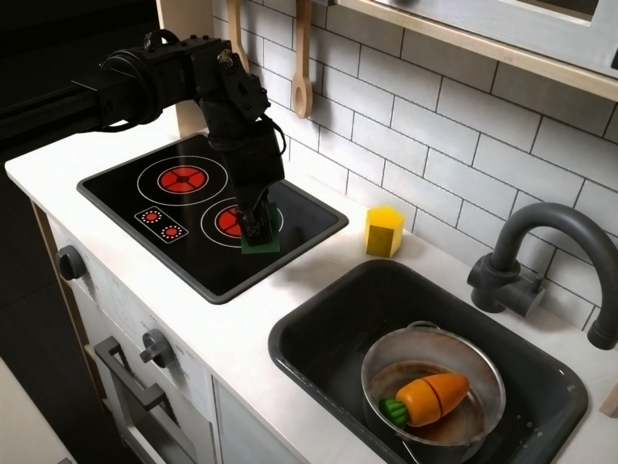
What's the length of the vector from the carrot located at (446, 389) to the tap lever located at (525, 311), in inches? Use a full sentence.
The actual distance between the carrot located at (446, 389) and the tap lever located at (525, 311) is close to 4 inches.
